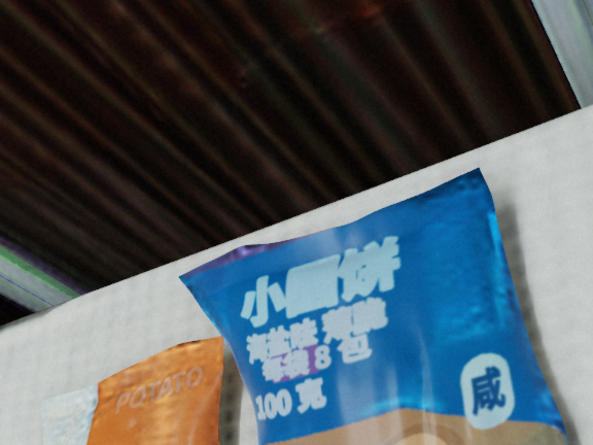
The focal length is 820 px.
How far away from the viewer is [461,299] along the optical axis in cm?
26.5

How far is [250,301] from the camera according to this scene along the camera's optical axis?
29.8cm

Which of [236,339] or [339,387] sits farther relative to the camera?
[236,339]

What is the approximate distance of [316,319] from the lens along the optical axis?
274 mm

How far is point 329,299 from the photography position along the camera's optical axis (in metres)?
0.28

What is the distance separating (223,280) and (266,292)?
0.03 m

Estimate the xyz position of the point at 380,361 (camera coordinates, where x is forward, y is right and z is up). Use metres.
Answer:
(0.256, 0.026, -0.043)

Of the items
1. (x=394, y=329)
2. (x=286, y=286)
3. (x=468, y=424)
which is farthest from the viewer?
(x=286, y=286)

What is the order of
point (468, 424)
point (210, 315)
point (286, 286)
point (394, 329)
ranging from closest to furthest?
point (468, 424) → point (394, 329) → point (286, 286) → point (210, 315)

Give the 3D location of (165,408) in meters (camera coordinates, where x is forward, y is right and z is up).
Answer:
(0.314, -0.051, -0.073)

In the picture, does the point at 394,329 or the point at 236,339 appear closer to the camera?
the point at 394,329

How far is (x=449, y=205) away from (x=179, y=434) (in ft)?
0.43

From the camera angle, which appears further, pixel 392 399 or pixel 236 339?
pixel 236 339

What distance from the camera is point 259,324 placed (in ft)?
0.95

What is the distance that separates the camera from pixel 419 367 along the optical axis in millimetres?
253

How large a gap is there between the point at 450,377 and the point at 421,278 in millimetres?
36

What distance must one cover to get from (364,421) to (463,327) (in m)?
0.04

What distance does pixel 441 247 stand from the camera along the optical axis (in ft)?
0.91

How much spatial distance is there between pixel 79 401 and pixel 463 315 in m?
0.17

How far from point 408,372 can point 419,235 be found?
2.07 inches

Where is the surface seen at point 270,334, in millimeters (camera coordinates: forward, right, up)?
(285, -9, -39)

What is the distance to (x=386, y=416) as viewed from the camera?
0.25 metres

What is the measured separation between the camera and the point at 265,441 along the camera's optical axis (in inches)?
10.78
